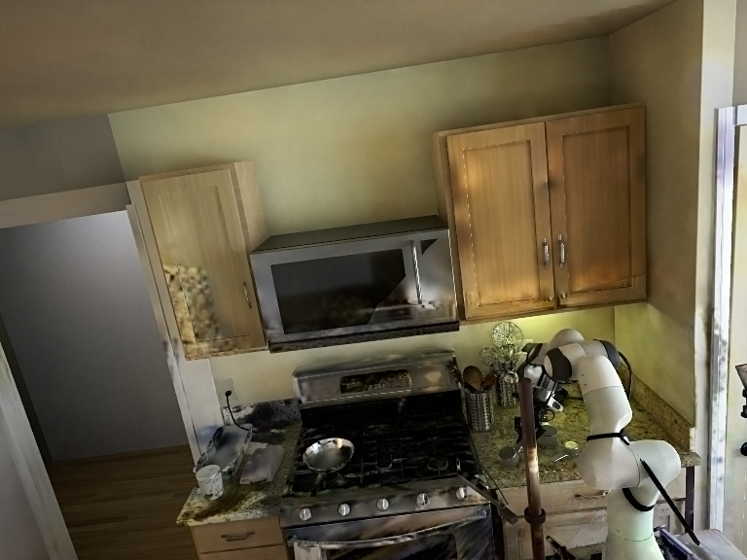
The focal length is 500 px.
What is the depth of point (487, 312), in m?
2.001
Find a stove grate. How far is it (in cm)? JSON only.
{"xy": [294, 466], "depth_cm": 204.8}
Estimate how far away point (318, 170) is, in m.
2.185
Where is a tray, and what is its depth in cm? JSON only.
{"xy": [229, 450], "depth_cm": 226.8}
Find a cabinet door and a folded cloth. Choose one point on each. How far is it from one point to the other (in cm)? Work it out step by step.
Cabinet door: at (504, 225), depth ≈ 192.1 cm
Folded cloth: at (266, 463), depth ≈ 209.1 cm
Offset across the image ≈ 136.8 cm
Depth offset = 209.1 − 192.1 = 17.0 cm
Total distance = √(offset across the image² + depth offset²) = √(136.8² + 17.0²) = 137.9 cm
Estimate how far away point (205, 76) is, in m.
1.634
